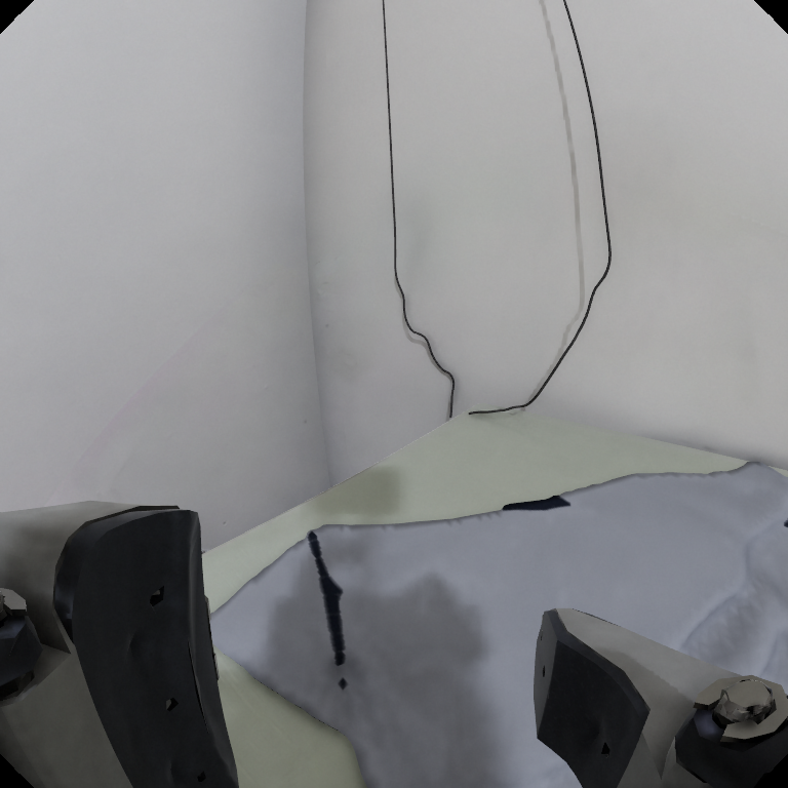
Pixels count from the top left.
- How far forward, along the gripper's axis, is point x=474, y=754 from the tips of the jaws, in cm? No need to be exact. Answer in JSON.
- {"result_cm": 5}
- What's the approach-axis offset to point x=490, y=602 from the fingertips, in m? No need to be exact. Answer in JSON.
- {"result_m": 0.14}
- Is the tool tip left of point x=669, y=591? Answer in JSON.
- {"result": true}
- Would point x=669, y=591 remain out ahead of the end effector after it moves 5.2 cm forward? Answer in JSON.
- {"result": true}
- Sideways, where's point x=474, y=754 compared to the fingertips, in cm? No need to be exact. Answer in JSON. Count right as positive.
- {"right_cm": 4}
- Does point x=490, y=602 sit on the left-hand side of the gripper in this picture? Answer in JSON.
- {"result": false}
